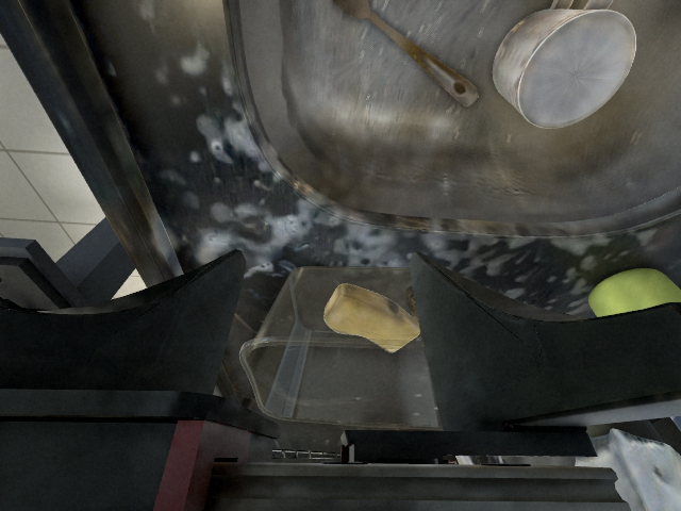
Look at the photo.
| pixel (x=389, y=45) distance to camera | 0.297 metres |
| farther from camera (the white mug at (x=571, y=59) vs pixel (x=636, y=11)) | pixel (x=636, y=11) |
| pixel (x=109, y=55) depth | 0.162 metres |
